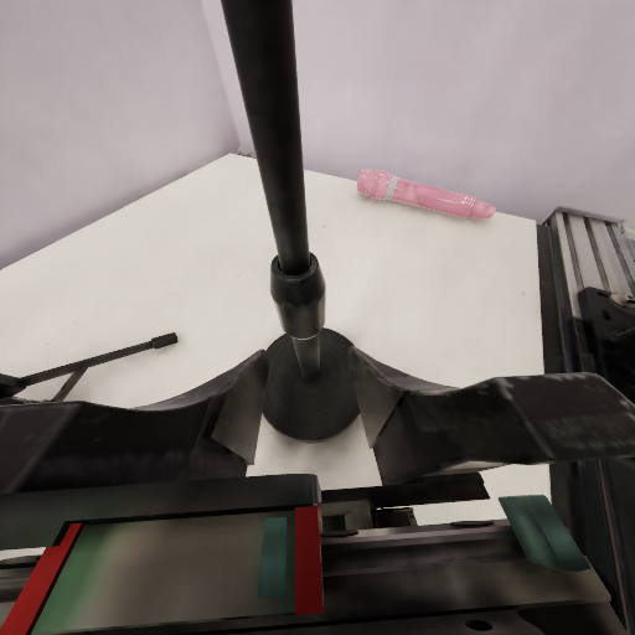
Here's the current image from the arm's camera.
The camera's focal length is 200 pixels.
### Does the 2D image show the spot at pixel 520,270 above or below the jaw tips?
Above.

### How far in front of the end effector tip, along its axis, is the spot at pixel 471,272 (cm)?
14.4 cm.

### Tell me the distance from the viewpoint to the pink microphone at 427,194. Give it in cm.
34.4 cm.

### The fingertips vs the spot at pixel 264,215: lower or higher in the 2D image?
Lower.

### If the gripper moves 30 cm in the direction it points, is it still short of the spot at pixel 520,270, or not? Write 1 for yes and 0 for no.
0

